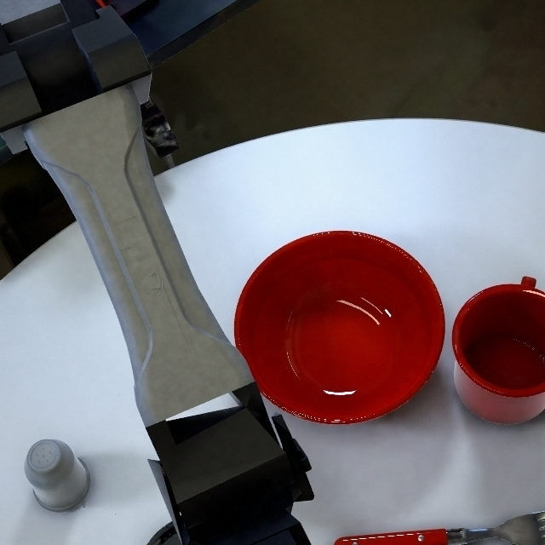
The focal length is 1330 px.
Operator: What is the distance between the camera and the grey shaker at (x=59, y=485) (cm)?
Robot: 99.6cm
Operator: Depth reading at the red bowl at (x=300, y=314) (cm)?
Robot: 109.3cm
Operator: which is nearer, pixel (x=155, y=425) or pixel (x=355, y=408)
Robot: pixel (x=155, y=425)
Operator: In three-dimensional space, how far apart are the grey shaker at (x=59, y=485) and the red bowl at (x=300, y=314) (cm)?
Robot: 24.2cm
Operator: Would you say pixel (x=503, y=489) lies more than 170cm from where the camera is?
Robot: no
